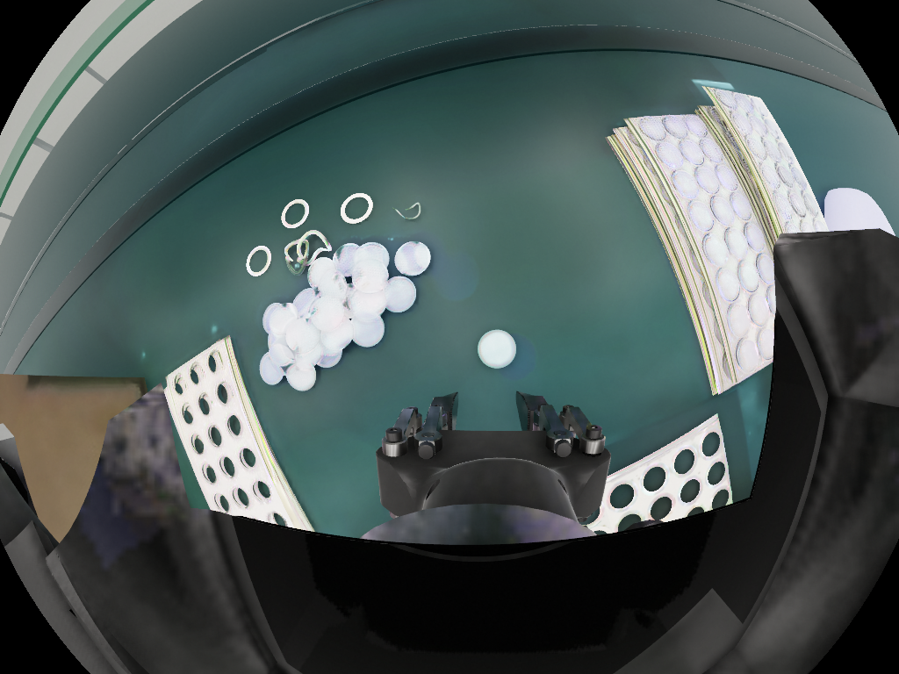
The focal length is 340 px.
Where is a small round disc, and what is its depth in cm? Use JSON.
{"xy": [497, 346], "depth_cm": 27.6}
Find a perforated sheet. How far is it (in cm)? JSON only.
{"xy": [299, 515], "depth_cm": 27.9}
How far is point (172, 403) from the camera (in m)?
0.300
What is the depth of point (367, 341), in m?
0.286
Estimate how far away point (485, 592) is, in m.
0.014
